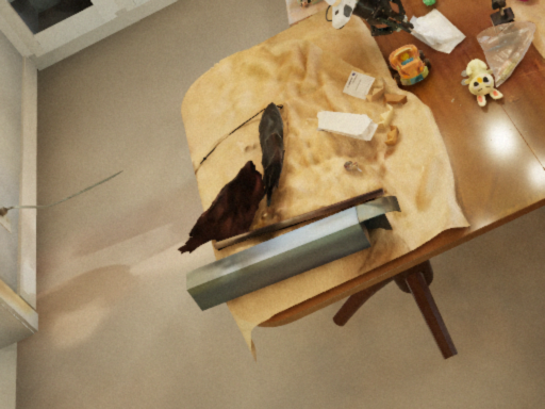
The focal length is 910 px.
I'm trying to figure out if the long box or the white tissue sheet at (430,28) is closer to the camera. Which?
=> the long box
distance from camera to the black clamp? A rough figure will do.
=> 7 feet
